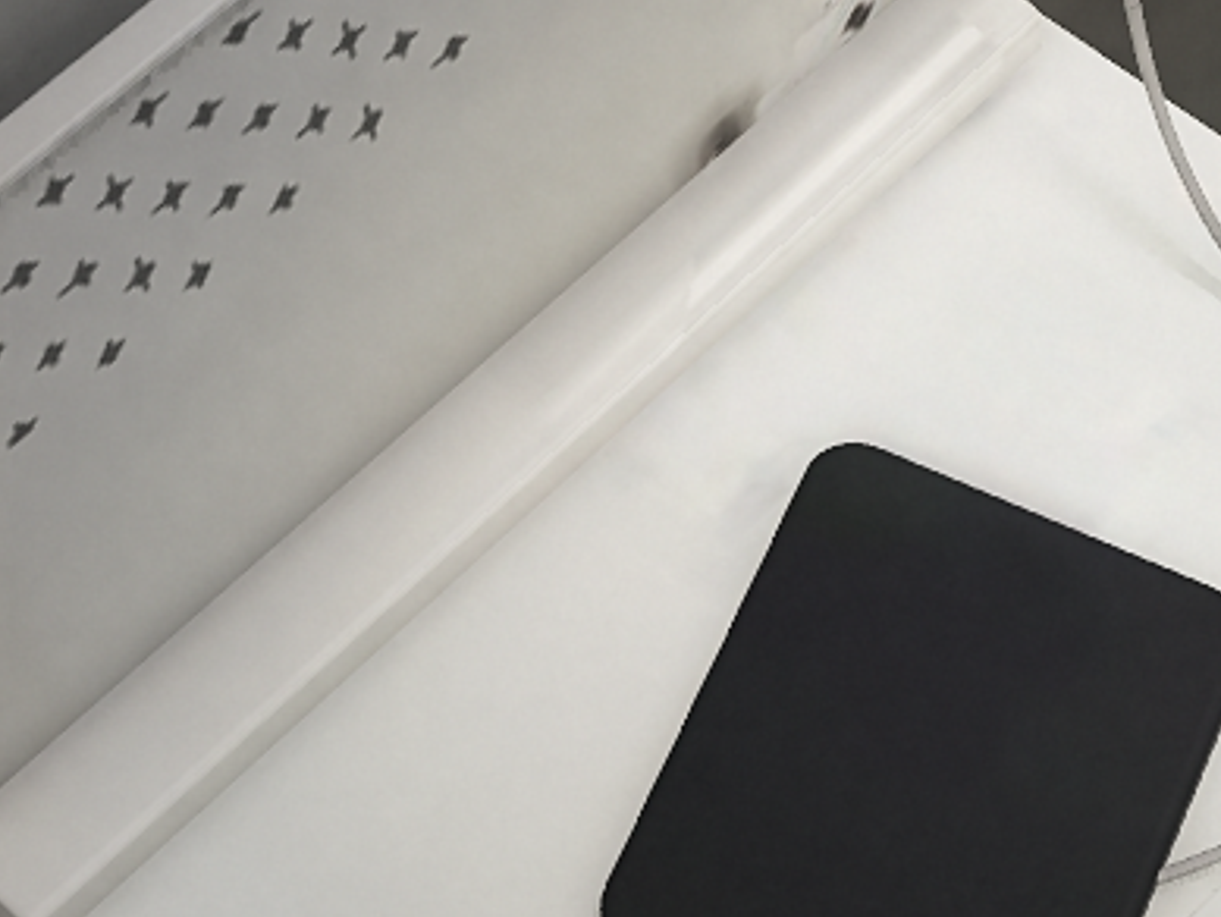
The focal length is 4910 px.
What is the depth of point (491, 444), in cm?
116.3
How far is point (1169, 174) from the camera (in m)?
1.220
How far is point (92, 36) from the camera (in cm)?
101.3
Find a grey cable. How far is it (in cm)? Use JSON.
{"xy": [1162, 120], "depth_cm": 115.8}
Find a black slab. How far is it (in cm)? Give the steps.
Position in the image: (852, 871)
Endpoints: (703, 678), (1157, 885)
Size in pixels = sqrt((1157 - 703)^2 + (885 - 678)^2) = 499 px
True size ≈ 11.8 cm
Depth = focal length * true size / size in pixels = 4910 * 11.8 / 499 = 116.1 cm
